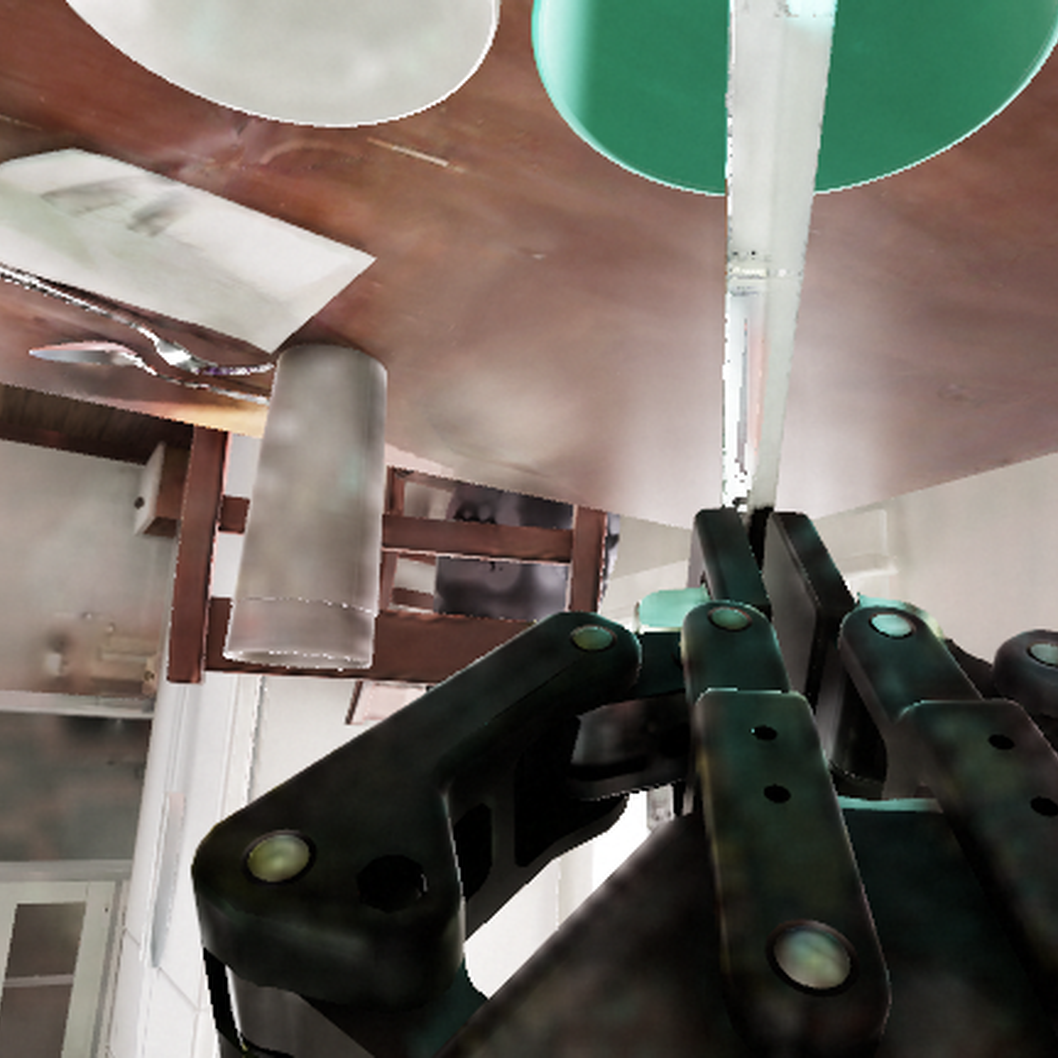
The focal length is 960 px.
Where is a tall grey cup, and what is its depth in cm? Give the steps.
Location: (309, 454)
Edge pixels: (304, 599), (326, 345)
Size in the image = sqrt((326 - 304)**2 + (599 - 345)**2) = 255 px
True size ~ 16.4 cm
Distance from the camera = focal length * true size / size in the image = 960 * 16.4 / 255 = 61.7 cm
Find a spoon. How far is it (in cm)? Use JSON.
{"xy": [113, 356], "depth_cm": 64.1}
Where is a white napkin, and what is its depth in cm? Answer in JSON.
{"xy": [128, 236], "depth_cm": 49.5}
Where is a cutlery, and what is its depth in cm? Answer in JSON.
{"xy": [202, 366], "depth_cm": 60.9}
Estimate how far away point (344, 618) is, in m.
0.577
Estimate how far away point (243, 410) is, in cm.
74.2
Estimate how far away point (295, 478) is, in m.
0.586
